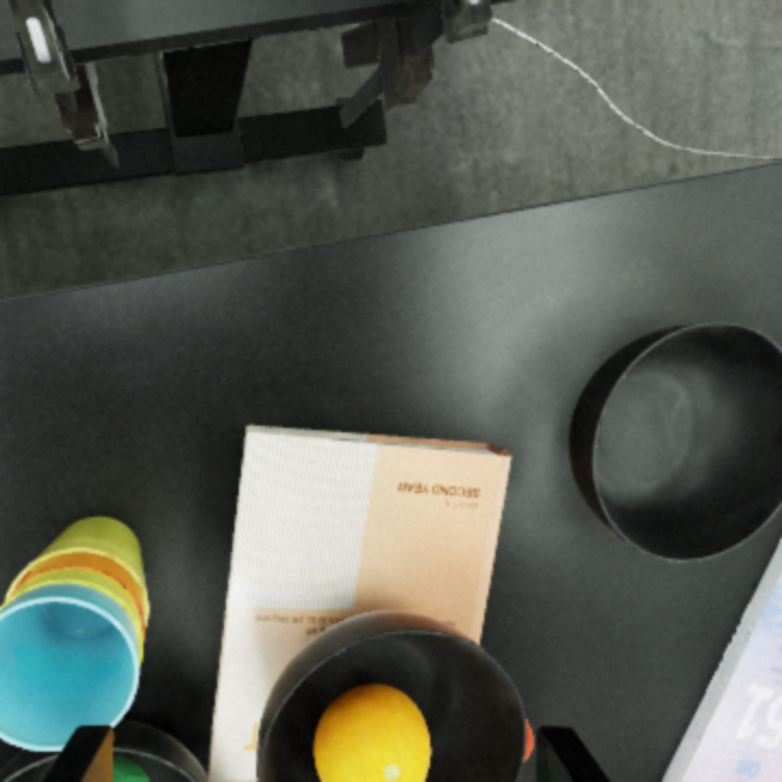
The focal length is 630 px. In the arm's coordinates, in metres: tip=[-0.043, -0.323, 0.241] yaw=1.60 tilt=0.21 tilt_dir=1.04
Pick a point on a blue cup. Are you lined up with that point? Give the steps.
Blue cup: at (77, 635)
Spot straight below the gripper: (233, 432)
Offset right in the picture ≈ -0.099 m
Offset up in the picture ≈ -0.106 m
Picture right, in the arm's axes = (cos(yaw), sin(yaw)) = (cos(1.60), sin(1.60)) = (-0.029, 1.000)
Picture up, in the arm's axes = (-sin(yaw), cos(yaw)) = (-1.000, -0.029)
Move = offset right × picture right + offset up × picture up = -0.099 × (-0.029, 1.000) + (-0.106) × (-1.000, -0.029) = (0.109, -0.096) m
Goal = tip + move = (-0.043, -0.323) + (0.109, -0.096) = (0.066, -0.419) m
Length of the move = √(0.109² + (-0.096)²) = 0.145 m
Lined up (within 0.02 m)? 0.145 ≥ 0.02, so no
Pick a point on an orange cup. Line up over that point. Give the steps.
Orange cup: at (87, 563)
Spot straight below the gripper: (233, 432)
Offset right in the picture ≈ -0.084 m
Offset up in the picture ≈ -0.046 m
Picture right, in the arm's axes = (cos(yaw), sin(yaw)) = (cos(1.60), sin(1.60)) = (-0.029, 1.000)
Picture up, in the arm's axes = (-sin(yaw), cos(yaw)) = (-1.000, -0.029)
Move = offset right × picture right + offset up × picture up = -0.084 × (-0.029, 1.000) + (-0.046) × (-1.000, -0.029) = (0.048, -0.083) m
Goal = tip + move = (-0.043, -0.323) + (0.048, -0.083) = (0.005, -0.406) m
Length of the move = √(0.048² + (-0.083)²) = 0.096 m
Lined up to begin with (within 0.02 m)? 0.096 ≥ 0.02, so no
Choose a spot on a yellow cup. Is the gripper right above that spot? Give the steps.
Yellow cup: at (55, 576)
Spot straight below the gripper: (233, 432)
Offset right in the picture ≈ -0.096 m
Offset up in the picture ≈ -0.043 m
Picture right, in the arm's axes = (cos(yaw), sin(yaw)) = (cos(1.60), sin(1.60)) = (-0.029, 1.000)
Picture up, in the arm's axes = (-sin(yaw), cos(yaw)) = (-1.000, -0.029)
Move = offset right × picture right + offset up × picture up = -0.096 × (-0.029, 1.000) + (-0.043) × (-1.000, -0.029) = (0.046, -0.095) m
Goal = tip + move = (-0.043, -0.323) + (0.046, -0.095) = (0.003, -0.418) m
Length of the move = √(0.046² + (-0.095)²) = 0.106 m
Lined up (within 0.02 m)? 0.106 ≥ 0.02, so no
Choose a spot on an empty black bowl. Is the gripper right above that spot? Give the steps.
Empty black bowl: at (644, 439)
Spot straight below the gripper: (233, 432)
Offset right in the picture ≈ 0.320 m
Offset up in the picture ≈ -0.017 m
Picture right, in the arm's axes = (cos(yaw), sin(yaw)) = (cos(1.60), sin(1.60)) = (-0.029, 1.000)
Picture up, in the arm's axes = (-sin(yaw), cos(yaw)) = (-1.000, -0.029)
Move = offset right × picture right + offset up × picture up = 0.320 × (-0.029, 1.000) + (-0.017) × (-1.000, -0.029) = (0.008, 0.320) m
Goal = tip + move = (-0.043, -0.323) + (0.008, 0.320) = (-0.035, -0.003) m
Length of the move = √(0.008² + 0.320²) = 0.320 m
Lined up (within 0.02 m)? 0.320 ≥ 0.02, so no
